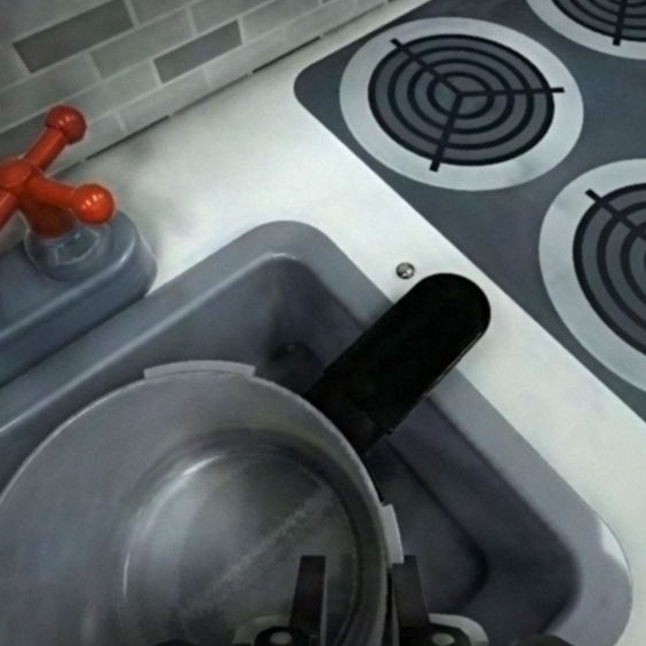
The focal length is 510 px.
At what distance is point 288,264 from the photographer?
0.694 feet

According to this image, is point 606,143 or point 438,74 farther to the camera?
point 438,74

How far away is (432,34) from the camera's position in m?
0.265

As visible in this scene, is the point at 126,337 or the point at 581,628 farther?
the point at 126,337

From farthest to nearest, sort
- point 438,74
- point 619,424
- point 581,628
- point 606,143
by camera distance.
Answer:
point 438,74 → point 606,143 → point 619,424 → point 581,628

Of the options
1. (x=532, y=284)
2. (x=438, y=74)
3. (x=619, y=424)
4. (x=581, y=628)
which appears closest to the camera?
(x=581, y=628)

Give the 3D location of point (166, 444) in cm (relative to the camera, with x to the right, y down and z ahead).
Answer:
(-6.6, 5.1, 22.1)

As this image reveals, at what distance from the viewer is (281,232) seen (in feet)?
0.698

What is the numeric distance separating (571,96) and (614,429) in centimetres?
16.4

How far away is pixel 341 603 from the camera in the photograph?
21.2 centimetres

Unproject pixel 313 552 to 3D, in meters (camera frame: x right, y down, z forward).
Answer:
(-0.004, 0.097, 0.221)

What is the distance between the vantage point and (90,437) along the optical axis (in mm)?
179

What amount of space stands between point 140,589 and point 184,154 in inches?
7.44

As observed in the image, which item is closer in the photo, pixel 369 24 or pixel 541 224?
pixel 541 224

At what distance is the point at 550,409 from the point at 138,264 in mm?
158

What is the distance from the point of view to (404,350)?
172 millimetres

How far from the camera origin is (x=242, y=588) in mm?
218

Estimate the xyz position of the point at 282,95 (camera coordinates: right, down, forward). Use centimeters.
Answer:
(-1.9, -11.1, 24.9)

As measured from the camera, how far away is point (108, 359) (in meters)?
0.192

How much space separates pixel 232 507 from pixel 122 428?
0.069m

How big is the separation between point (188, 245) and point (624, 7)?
269mm

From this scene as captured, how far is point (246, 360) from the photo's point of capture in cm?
25.4

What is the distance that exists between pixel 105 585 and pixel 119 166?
0.585 feet
